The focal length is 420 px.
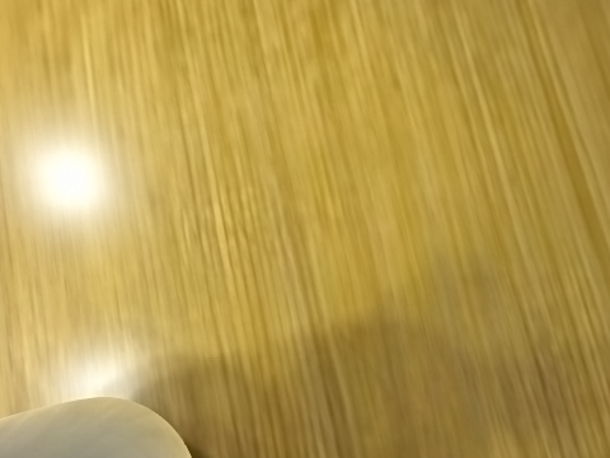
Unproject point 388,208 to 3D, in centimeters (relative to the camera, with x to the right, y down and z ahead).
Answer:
(3.7, -0.8, 25.8)

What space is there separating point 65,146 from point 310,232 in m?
0.15

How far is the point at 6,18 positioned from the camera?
0.23m

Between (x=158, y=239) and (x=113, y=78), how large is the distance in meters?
0.10

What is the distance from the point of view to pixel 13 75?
0.723 feet

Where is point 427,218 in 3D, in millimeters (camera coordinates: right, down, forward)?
(58, -2, 263)

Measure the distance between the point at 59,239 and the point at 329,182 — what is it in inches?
6.09

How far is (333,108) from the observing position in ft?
0.88

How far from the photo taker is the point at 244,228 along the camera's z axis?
0.761 ft

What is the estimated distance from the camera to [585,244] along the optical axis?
0.28 m

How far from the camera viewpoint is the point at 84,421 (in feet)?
0.28

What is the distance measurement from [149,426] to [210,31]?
231mm

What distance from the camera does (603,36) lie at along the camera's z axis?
1.071 ft

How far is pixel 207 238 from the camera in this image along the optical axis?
0.23 meters

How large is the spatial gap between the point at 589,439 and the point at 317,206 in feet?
0.60

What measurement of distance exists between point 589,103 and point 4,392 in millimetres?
366

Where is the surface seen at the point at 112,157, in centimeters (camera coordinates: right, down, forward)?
(-11.3, -4.0, 22.3)

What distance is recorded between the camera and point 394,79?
28.3 centimetres
